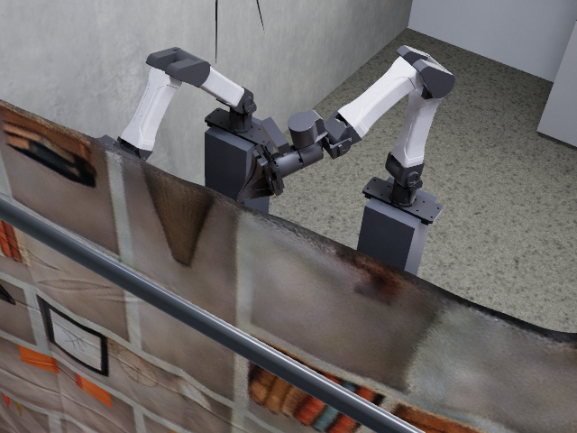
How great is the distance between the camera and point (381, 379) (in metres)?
0.771

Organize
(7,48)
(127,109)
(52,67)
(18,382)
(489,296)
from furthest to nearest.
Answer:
(489,296)
(127,109)
(52,67)
(7,48)
(18,382)

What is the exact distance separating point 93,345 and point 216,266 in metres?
0.329

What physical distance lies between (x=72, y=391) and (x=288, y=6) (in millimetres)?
2263

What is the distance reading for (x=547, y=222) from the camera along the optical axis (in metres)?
3.273

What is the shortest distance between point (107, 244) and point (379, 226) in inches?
47.52

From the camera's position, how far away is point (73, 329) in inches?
40.32

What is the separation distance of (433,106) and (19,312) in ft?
3.434

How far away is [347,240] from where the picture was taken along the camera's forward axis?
10.205 feet

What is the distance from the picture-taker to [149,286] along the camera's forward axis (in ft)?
2.189

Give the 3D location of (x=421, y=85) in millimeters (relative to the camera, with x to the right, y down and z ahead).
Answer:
(287, -283, 1681)

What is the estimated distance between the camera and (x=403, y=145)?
183.2cm

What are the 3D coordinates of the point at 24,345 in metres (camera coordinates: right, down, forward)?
(-0.383, 0.187, 1.131)

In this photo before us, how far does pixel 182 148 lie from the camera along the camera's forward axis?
113.87 inches

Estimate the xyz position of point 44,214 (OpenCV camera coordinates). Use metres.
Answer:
(-0.278, -0.003, 0.887)

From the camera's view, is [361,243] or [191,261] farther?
[361,243]

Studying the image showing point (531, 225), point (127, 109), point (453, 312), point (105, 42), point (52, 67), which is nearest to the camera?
point (453, 312)

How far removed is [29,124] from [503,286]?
2469 mm

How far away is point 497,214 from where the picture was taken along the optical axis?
328.7cm

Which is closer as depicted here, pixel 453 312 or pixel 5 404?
pixel 453 312

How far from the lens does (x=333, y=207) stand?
324.3 centimetres

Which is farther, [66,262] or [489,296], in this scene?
[489,296]

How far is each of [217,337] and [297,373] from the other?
0.074m
